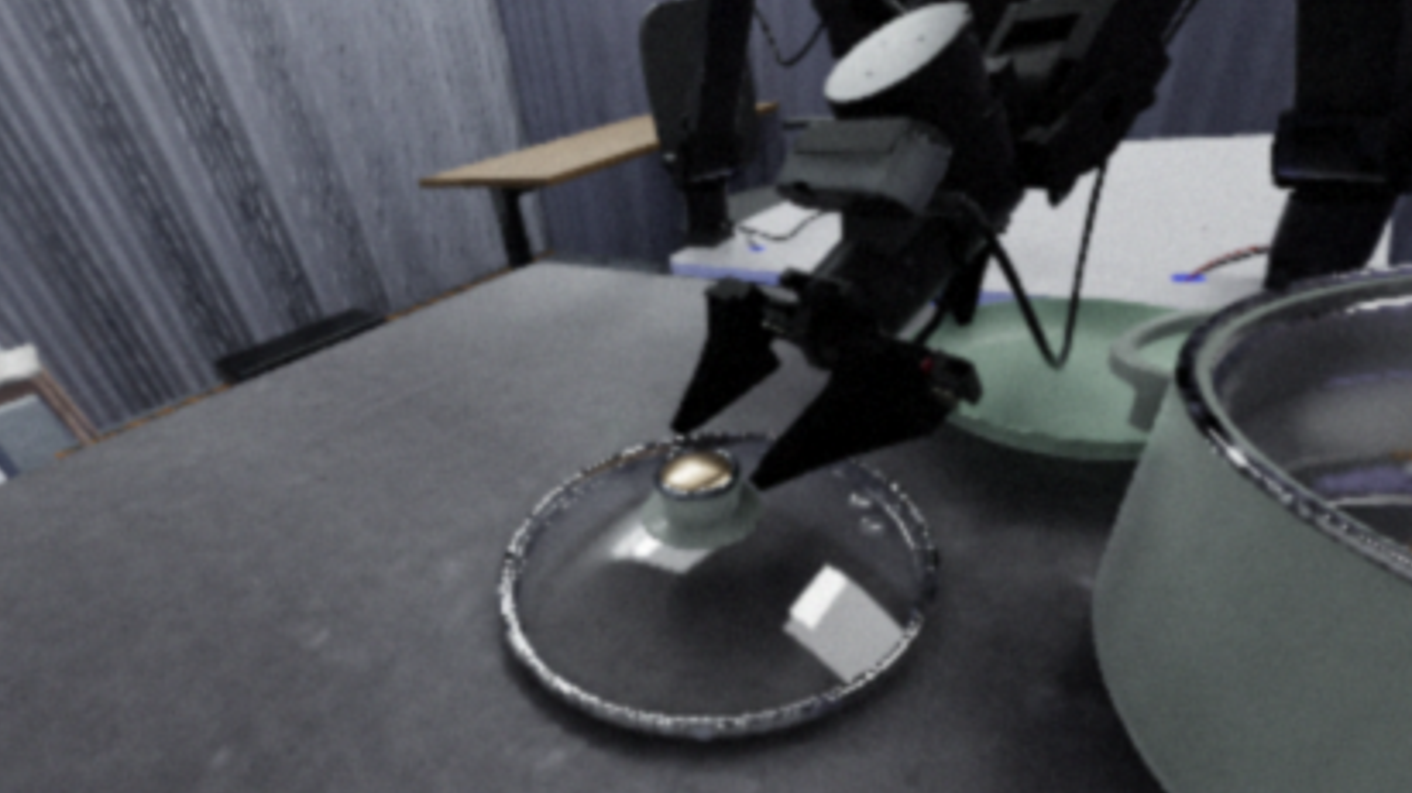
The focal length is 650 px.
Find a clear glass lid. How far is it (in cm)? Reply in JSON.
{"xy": [785, 592], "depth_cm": 29.9}
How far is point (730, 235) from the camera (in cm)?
90.9
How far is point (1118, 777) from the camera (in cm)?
23.4
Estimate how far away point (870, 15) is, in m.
0.448
